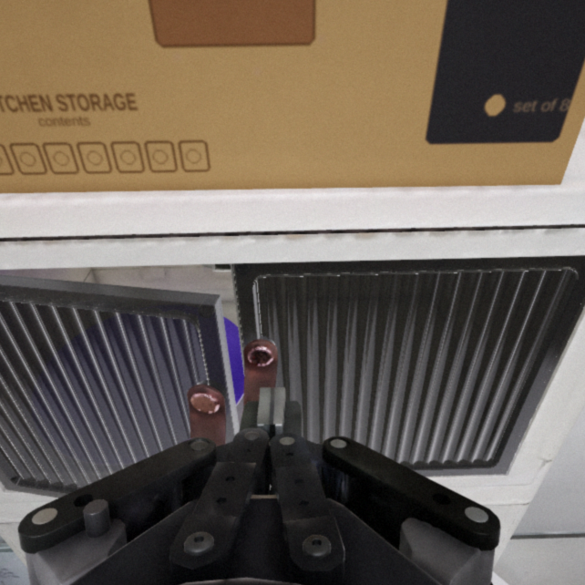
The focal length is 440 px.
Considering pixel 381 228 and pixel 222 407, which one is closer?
pixel 381 228

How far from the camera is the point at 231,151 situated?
0.649ft

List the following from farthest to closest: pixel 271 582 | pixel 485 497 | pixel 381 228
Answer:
pixel 485 497 → pixel 381 228 → pixel 271 582

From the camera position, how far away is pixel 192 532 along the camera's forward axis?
0.101m

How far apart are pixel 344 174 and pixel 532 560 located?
1.332 m

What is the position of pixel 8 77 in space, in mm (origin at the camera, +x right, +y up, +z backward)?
(-114, 86, -180)

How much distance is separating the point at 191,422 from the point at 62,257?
0.108 metres

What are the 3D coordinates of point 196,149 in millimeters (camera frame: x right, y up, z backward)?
(-43, 63, -197)

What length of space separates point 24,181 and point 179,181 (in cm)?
7.1

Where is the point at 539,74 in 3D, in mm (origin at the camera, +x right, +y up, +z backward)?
(101, 89, -179)

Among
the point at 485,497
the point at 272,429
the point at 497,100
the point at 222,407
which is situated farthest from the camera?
the point at 485,497

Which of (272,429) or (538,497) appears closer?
(272,429)

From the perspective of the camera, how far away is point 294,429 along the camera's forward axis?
0.167 meters

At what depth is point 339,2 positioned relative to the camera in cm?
16.5

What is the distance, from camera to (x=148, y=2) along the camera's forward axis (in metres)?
0.165

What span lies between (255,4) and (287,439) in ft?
0.520

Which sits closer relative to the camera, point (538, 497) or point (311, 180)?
point (311, 180)

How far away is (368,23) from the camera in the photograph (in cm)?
16.9

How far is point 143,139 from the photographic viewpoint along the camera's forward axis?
0.195 metres

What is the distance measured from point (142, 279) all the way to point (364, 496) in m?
0.498

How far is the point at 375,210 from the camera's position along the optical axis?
0.686ft

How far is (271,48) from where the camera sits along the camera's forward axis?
17.4 centimetres

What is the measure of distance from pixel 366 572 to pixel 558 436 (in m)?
0.285
